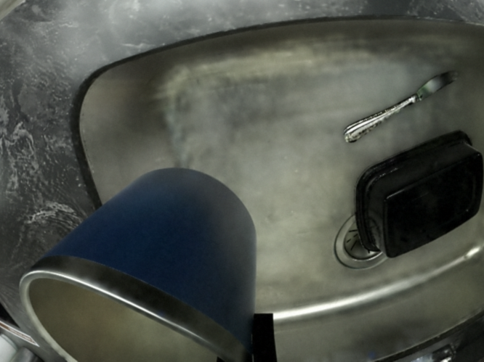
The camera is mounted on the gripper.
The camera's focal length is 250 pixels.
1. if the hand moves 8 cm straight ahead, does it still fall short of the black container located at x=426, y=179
Yes.
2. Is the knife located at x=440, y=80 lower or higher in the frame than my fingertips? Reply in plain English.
In the frame, the knife located at x=440, y=80 appears higher than the fingertips.
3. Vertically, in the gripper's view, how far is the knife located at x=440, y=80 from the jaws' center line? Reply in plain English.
It's 11.8 cm up.
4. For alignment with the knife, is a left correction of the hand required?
No.
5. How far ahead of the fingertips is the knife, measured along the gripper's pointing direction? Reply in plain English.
Estimated 21.3 cm.
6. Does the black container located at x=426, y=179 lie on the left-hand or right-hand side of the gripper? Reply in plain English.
Right, no doubt.
